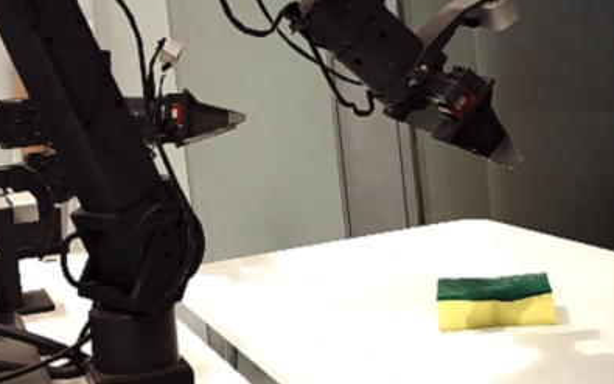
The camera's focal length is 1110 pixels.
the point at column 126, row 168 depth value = 74.0 cm
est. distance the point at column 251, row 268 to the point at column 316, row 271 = 9.6 cm
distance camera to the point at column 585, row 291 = 108.9 cm
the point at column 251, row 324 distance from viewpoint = 109.3 cm
